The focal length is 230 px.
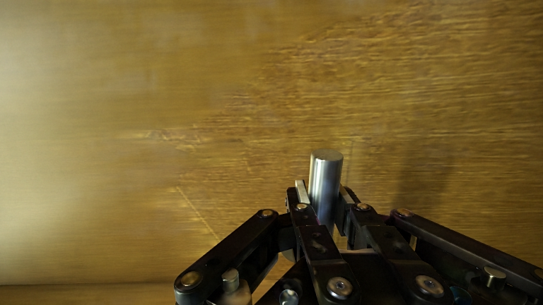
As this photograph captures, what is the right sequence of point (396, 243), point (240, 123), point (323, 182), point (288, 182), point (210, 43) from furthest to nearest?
point (288, 182) → point (240, 123) → point (210, 43) → point (323, 182) → point (396, 243)

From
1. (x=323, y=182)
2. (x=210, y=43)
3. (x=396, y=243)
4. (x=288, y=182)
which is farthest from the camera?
(x=288, y=182)

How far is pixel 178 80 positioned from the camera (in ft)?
0.543

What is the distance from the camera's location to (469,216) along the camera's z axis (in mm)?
211

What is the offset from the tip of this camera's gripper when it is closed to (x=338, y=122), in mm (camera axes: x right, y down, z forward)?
(19, -52, 10)

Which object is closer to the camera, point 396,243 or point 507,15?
point 396,243

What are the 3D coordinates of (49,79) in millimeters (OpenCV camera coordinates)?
(-160, -53, 166)

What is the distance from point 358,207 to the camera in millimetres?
120

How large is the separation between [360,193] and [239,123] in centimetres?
12.1

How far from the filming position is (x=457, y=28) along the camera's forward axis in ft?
0.495

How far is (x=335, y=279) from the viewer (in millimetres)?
67

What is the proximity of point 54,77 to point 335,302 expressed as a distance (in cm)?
22.3

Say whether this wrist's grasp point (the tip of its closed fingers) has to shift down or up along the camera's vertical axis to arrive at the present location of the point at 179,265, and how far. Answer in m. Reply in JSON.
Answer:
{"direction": "down", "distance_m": 0.089}

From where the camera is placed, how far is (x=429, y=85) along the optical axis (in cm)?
16.5

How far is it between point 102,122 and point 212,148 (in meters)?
0.086

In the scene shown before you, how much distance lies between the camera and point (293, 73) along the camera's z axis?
16.3cm

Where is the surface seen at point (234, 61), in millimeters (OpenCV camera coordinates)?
(-26, -64, 160)

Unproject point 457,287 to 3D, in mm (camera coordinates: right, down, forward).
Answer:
(56, 41, 70)

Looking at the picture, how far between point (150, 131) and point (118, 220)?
0.332 ft

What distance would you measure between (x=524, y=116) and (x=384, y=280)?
0.195 m

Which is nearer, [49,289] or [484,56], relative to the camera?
[484,56]

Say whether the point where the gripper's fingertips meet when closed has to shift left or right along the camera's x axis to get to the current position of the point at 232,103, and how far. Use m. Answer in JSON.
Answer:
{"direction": "left", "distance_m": 0.062}

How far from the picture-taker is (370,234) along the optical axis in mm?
93

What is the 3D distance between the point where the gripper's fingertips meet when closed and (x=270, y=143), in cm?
5.2

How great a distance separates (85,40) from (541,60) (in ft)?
1.021

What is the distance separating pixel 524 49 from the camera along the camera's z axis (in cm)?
15.5

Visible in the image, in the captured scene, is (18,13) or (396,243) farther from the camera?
(18,13)
